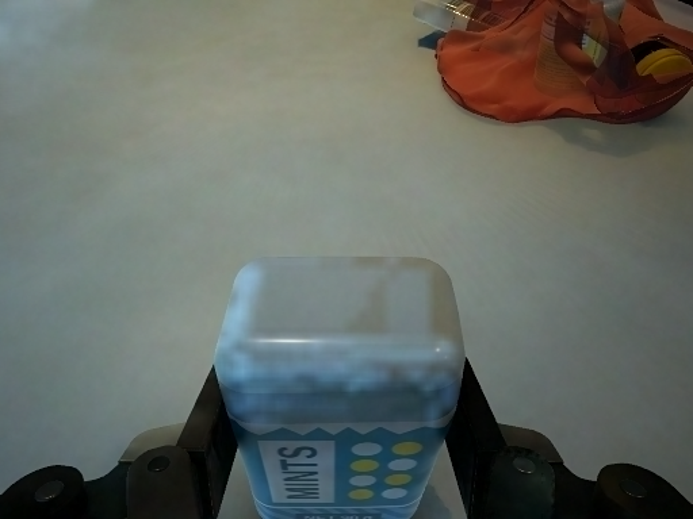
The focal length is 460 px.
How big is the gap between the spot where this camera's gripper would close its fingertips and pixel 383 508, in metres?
0.047

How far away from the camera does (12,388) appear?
0.705ft

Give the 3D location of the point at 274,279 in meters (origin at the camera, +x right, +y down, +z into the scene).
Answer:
(-0.018, 0.005, 0.116)

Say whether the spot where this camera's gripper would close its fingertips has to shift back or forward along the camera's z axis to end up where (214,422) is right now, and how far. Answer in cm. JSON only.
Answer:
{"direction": "back", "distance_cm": 3.5}

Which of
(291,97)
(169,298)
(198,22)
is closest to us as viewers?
(169,298)

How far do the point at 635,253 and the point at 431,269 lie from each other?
0.694ft

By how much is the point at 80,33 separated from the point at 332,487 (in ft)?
1.834

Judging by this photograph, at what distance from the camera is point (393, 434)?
115mm

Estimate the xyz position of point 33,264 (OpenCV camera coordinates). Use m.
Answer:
(-0.181, 0.003, 0.269)

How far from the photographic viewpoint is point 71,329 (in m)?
0.237

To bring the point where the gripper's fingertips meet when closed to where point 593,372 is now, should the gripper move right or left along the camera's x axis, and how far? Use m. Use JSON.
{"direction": "right", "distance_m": 0.117}

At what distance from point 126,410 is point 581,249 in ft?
0.841

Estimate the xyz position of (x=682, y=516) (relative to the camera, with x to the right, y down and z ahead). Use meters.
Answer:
(0.058, 0.044, 0.080)

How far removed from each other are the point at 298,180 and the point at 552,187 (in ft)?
0.568

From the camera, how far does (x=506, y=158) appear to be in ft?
1.105

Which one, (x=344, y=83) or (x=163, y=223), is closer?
(x=163, y=223)

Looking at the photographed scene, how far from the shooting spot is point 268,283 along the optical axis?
0.376 feet

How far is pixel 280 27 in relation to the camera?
50.9 centimetres

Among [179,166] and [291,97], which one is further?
[291,97]

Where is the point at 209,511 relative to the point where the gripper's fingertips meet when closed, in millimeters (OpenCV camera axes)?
(-30, 21, -37)

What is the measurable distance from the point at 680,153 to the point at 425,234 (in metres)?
0.213

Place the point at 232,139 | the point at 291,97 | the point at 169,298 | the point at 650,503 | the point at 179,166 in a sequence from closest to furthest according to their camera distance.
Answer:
the point at 650,503, the point at 169,298, the point at 179,166, the point at 232,139, the point at 291,97

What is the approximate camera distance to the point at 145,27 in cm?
51.2

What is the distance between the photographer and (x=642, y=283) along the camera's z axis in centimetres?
25.5

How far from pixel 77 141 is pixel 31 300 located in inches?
6.30

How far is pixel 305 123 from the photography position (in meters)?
0.372

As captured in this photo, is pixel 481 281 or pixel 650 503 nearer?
pixel 650 503
